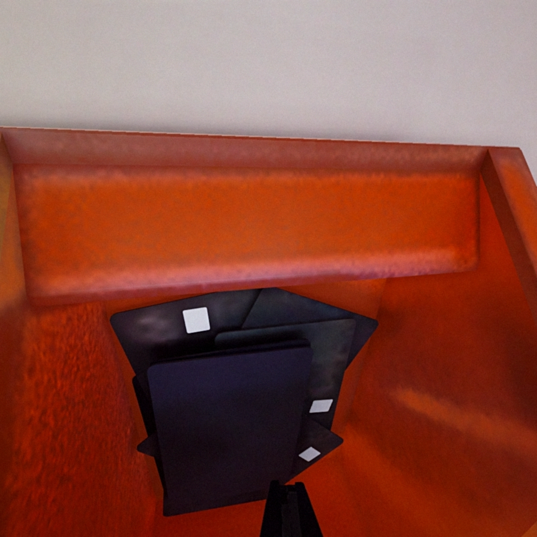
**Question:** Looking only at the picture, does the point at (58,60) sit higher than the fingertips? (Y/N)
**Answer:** Y

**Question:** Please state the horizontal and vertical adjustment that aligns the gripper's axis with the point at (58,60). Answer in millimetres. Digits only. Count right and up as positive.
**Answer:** (-54, 125)

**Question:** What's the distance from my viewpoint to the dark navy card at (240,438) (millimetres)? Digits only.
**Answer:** 112

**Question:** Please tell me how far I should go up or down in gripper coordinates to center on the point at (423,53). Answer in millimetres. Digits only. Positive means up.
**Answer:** 132

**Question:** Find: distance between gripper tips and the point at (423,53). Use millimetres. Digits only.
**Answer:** 142

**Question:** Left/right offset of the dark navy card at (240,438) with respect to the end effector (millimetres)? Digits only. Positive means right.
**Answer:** -17

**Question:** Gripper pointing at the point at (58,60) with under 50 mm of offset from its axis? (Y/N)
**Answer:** N

